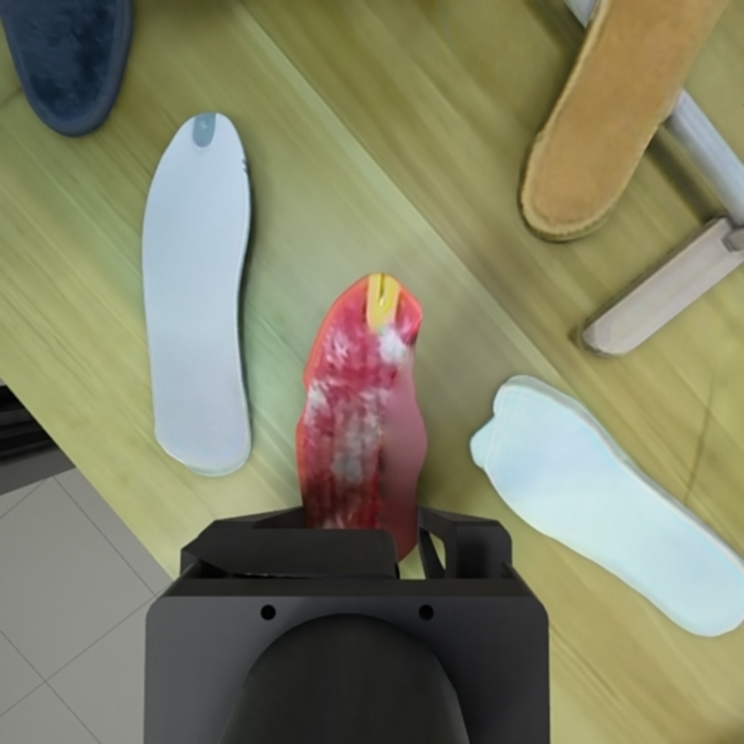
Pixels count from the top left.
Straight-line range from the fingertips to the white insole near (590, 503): 15.4 cm.
